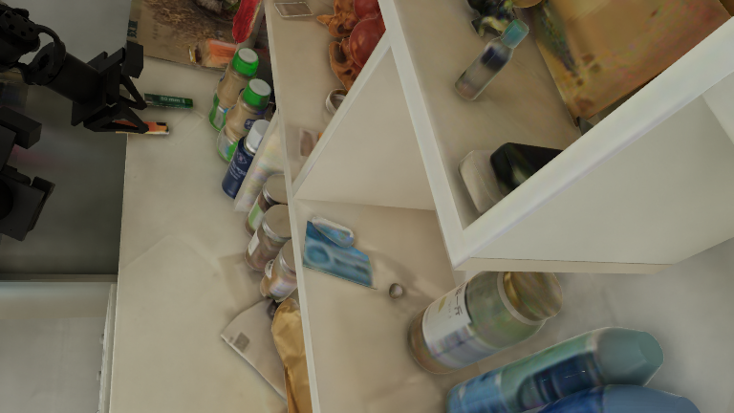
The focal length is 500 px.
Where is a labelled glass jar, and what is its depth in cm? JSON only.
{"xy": [485, 324], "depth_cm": 43.7}
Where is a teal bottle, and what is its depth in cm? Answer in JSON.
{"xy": [598, 352], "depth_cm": 36.8}
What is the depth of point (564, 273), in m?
0.469
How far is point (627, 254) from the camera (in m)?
0.338
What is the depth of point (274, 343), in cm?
71.9
